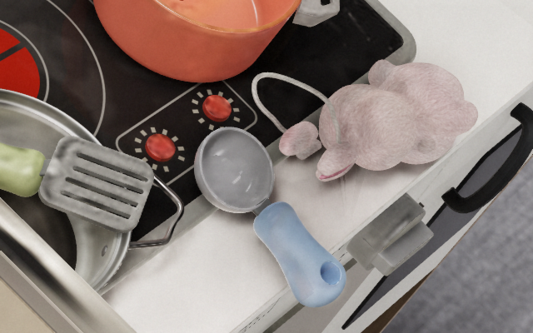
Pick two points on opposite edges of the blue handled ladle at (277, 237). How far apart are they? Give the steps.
Actual span ≈ 8.3 cm
Edge pixels: (209, 134), (323, 306)
Apparent span = √((323 − 209)² + (306 − 134)²) = 206 px
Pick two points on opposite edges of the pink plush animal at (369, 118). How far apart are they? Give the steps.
Actual span ≈ 8.6 cm
Edge pixels: (278, 128), (476, 107)
Apparent span = √((476 − 278)² + (128 − 107)²) = 199 px
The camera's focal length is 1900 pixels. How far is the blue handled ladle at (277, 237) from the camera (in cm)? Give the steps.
Depth = focal length × actual span / apparent span = 1900 × 8.3 / 206 = 76.6 cm
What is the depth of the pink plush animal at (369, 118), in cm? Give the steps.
Depth = focal length × actual span / apparent span = 1900 × 8.6 / 199 = 82.1 cm
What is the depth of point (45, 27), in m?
0.785
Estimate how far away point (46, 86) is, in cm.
76.7
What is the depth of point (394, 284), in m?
1.194
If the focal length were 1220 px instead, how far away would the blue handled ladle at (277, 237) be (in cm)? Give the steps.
Depth = focal length × actual span / apparent span = 1220 × 8.3 / 206 = 49.2 cm
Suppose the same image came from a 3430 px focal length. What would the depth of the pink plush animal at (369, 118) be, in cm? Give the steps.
Depth = focal length × actual span / apparent span = 3430 × 8.6 / 199 = 148.2 cm
